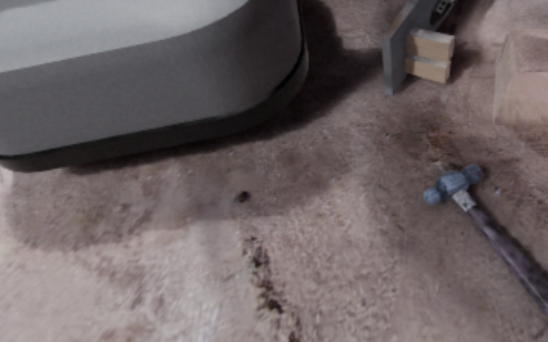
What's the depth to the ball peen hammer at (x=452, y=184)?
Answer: The camera is 49.9 cm from the ball peen hammer at (x=452, y=184).
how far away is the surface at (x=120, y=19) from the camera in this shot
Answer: The surface at (x=120, y=19) sits about 49.0 cm away.
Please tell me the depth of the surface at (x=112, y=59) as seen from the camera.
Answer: I'd say 49.6 cm.
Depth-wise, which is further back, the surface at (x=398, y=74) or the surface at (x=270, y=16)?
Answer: Looks like the surface at (x=398, y=74).
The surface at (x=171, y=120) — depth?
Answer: The surface at (x=171, y=120) sits about 58.8 cm away.
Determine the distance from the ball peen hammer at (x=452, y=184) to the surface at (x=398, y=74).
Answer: Around 23.6 cm.
